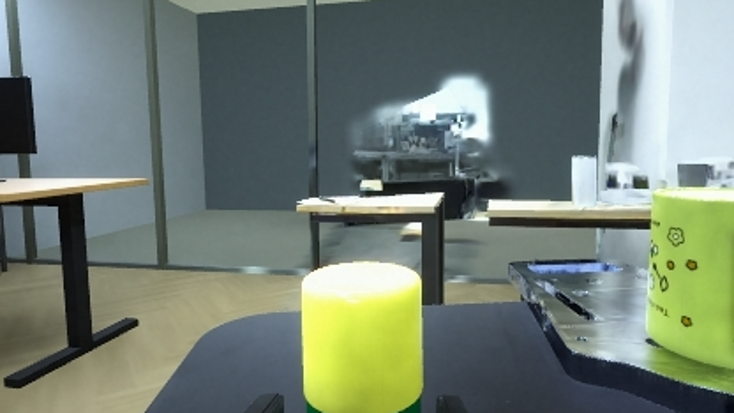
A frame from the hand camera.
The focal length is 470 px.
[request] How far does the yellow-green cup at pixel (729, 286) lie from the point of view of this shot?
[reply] 252 millimetres
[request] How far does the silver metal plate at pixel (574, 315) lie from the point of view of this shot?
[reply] 347 millimetres
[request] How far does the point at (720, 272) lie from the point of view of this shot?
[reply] 254 millimetres
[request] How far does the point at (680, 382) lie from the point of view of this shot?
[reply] 249 millimetres
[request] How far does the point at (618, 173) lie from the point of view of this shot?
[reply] 1371 millimetres
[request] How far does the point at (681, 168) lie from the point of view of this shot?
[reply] 1302 millimetres
